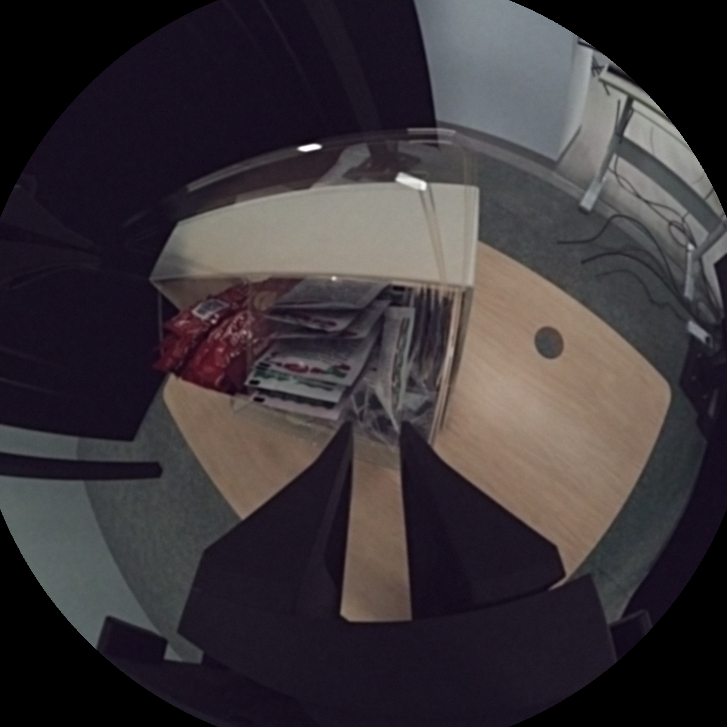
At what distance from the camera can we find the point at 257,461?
1.281 ft

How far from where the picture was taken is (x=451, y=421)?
1.069ft

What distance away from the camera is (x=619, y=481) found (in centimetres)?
23.0

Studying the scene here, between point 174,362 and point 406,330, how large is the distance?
19.0cm

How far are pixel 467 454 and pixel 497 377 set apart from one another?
0.348ft

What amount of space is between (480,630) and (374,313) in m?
0.18

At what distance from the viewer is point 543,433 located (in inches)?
11.27

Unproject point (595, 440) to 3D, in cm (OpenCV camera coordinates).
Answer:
(31.3, 10.4, 25.8)

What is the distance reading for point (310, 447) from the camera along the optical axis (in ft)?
1.22

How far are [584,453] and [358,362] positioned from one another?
0.33 meters

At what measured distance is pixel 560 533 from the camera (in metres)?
0.24

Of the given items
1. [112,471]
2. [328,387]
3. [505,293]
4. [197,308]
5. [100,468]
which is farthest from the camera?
[112,471]

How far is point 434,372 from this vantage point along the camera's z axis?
16.6 cm

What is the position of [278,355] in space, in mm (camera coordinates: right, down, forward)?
(-60, -6, 182)

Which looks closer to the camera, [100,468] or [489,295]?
[489,295]

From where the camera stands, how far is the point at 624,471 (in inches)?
9.07

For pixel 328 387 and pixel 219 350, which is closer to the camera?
pixel 328 387

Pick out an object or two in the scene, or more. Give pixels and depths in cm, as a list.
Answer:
- red sachet (183,347): 19.6 cm
- white herb sachet (336,375): 16.0 cm
